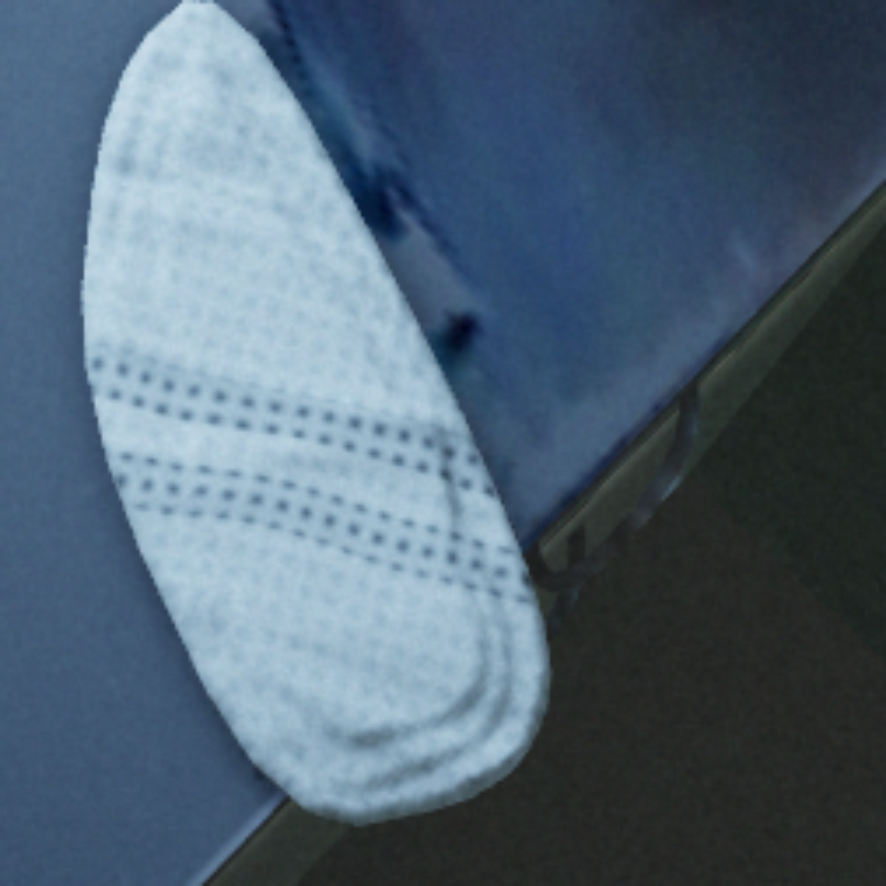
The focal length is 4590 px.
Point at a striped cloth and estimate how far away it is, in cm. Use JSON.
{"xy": [295, 379], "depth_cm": 141.9}
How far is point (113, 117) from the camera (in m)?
1.432
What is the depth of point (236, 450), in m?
1.407
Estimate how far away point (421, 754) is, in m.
1.399
